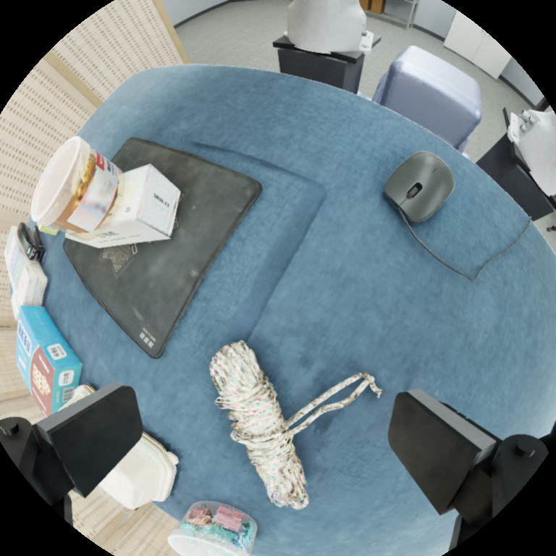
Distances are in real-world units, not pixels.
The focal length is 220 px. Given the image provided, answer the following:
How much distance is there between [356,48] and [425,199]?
0.348 meters

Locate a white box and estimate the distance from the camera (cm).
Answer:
(146, 214), 17.3 cm

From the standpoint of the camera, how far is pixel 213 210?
217mm

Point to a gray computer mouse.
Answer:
(430, 177)

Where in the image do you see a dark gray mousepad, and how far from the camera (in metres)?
(143, 309), 0.211 metres

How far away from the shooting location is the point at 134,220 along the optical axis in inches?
6.32

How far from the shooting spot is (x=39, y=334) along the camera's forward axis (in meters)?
0.183

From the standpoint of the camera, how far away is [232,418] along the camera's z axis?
0.520ft

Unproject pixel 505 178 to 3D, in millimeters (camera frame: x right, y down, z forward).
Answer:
(438, -192, 233)

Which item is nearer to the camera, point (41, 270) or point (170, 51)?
point (41, 270)

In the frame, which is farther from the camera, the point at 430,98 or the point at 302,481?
the point at 430,98

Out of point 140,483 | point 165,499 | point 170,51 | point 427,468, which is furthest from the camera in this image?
point 170,51

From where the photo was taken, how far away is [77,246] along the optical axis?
0.238m

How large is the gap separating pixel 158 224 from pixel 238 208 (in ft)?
0.272

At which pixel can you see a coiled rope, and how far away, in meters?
(260, 432), 0.151 meters

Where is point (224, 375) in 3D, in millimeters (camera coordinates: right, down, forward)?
(-43, 78, 163)

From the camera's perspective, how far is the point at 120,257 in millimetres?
223

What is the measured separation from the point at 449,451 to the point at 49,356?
1.257ft

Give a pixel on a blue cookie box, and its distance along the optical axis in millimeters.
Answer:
(45, 344), 180 millimeters

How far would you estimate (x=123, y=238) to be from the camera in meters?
0.203

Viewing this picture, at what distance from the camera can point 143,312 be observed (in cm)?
21.0

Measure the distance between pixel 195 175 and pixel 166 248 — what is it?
9.1cm
